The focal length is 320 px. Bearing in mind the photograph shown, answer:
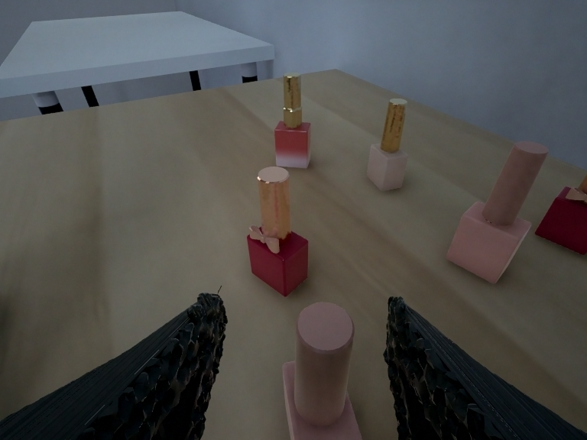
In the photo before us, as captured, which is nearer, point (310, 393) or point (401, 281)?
point (310, 393)

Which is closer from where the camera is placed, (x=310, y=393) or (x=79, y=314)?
(x=310, y=393)

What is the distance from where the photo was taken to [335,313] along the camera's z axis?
8.6 cm

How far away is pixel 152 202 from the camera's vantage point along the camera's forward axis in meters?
0.274

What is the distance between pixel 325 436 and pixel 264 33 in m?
0.955

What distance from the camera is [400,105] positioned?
0.242 meters

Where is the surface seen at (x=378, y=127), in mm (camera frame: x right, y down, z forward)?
(105, -114, 392)

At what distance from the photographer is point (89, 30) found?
3.557 ft

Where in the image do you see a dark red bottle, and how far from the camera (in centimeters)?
(278, 271), 18.1 centimeters

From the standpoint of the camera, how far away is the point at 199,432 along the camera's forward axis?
0.080m

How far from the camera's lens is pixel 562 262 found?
0.695 ft

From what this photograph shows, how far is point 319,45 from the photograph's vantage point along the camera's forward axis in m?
0.647

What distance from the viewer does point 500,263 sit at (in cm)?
18.8

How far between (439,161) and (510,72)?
0.428 ft

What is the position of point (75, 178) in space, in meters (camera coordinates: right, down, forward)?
(-0.211, -0.040, 0.308)

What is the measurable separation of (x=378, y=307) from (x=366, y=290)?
0.53 inches

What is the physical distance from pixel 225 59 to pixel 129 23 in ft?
2.317

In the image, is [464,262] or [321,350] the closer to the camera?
[321,350]

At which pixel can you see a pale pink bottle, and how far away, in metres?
[390,173], 0.271 metres
